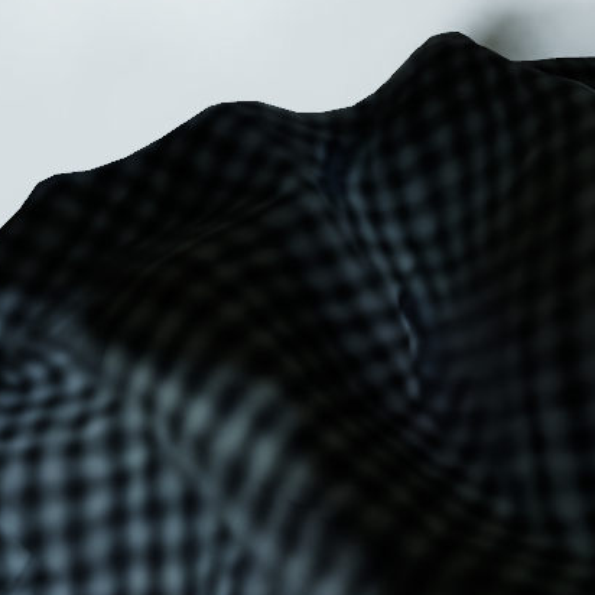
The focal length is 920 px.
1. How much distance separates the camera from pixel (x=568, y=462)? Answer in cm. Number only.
11.6
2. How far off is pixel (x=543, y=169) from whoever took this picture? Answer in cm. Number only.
13.9
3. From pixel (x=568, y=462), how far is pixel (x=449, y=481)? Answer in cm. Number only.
1.6
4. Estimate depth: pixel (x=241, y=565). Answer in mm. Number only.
143
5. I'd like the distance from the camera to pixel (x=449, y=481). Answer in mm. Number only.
121
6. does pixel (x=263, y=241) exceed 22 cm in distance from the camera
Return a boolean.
false
